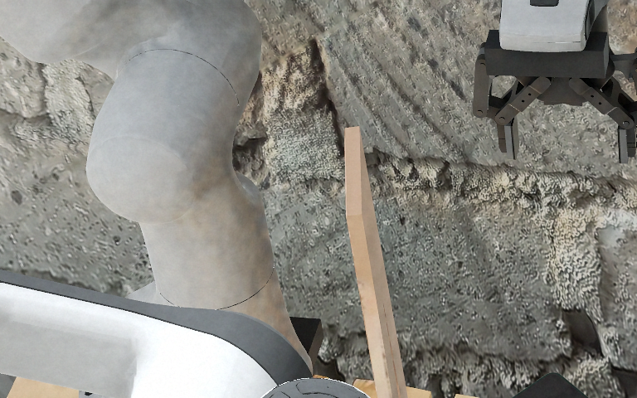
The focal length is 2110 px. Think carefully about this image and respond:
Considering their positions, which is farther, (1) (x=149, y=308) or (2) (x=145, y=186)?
(2) (x=145, y=186)

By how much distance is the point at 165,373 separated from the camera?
3.782 feet

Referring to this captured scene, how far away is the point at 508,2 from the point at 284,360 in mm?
505

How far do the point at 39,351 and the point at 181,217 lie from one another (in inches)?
22.94

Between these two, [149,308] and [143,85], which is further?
[143,85]

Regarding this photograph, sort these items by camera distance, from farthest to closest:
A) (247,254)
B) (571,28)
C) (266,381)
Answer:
1. (247,254)
2. (571,28)
3. (266,381)

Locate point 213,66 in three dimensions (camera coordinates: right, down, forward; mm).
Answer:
(-88, -111, 1772)

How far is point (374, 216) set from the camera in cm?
162.2

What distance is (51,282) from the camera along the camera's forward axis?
1186 millimetres

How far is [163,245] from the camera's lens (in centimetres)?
183.9

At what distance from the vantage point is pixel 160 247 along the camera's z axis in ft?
6.058

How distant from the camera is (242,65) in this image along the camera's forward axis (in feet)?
5.919

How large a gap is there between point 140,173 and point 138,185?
0.011m

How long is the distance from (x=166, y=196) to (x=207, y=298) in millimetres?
190

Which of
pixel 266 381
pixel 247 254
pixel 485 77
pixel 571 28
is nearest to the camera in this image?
pixel 266 381

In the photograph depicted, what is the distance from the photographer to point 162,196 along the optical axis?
1.709 meters

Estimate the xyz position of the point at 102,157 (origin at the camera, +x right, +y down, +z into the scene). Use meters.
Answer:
(-0.175, -0.034, 1.708)

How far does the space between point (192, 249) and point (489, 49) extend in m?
0.374

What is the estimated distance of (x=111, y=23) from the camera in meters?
1.751

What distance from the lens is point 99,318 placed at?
3.853 feet

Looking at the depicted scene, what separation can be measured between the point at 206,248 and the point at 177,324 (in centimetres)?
65.6

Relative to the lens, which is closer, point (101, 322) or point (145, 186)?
point (101, 322)

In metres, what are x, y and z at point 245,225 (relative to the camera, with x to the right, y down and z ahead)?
(-0.063, 0.023, 1.843)
